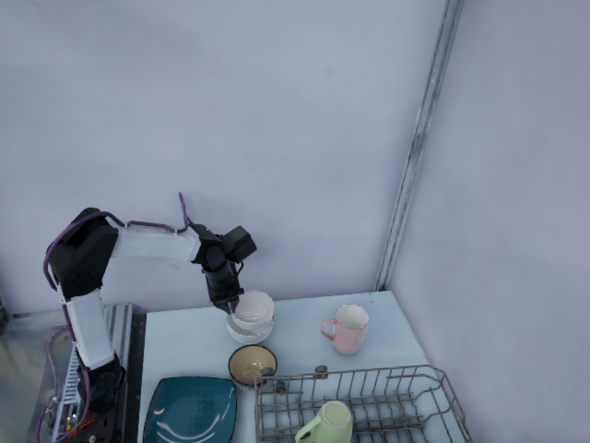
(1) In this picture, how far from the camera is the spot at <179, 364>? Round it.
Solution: 1.10 meters.
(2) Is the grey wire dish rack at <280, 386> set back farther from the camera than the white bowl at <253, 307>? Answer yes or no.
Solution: No.
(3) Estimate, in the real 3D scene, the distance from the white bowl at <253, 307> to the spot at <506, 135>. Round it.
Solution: 0.72 meters.
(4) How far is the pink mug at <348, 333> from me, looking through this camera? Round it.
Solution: 1.09 meters.
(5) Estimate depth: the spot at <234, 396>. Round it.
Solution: 1.01 meters.
